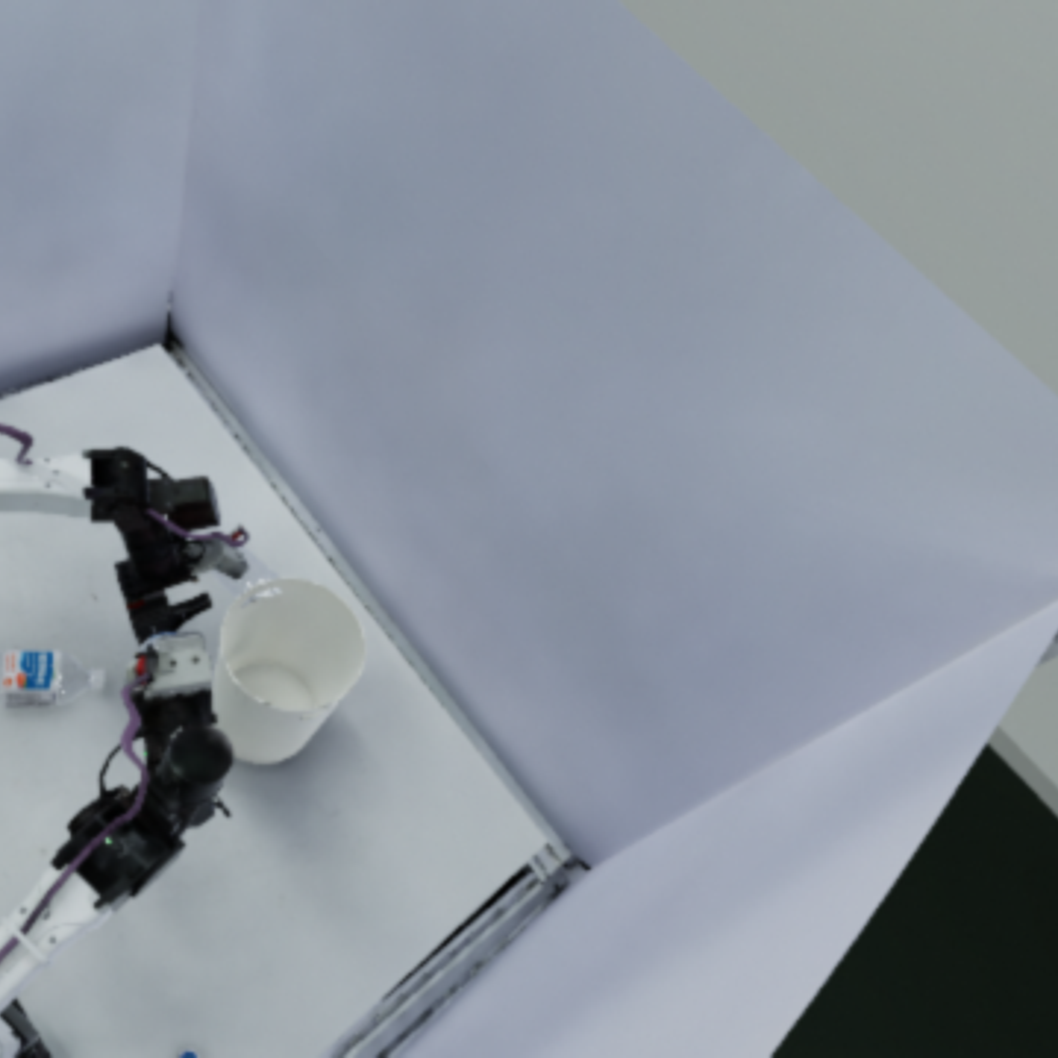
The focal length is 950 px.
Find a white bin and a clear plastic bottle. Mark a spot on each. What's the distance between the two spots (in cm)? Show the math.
White bin: pixel (312, 633), depth ≈ 138.4 cm
Clear plastic bottle: pixel (66, 674), depth ≈ 130.2 cm
Difference across the image ≈ 32.8 cm
Depth difference = 138.4 − 130.2 = 8.2 cm
Total distance = √(difference across the image² + depth difference²) = √(32.8² + 8.2²) = 33.8 cm
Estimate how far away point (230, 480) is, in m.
1.64
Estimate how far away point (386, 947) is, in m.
1.32
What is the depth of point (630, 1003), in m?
0.74
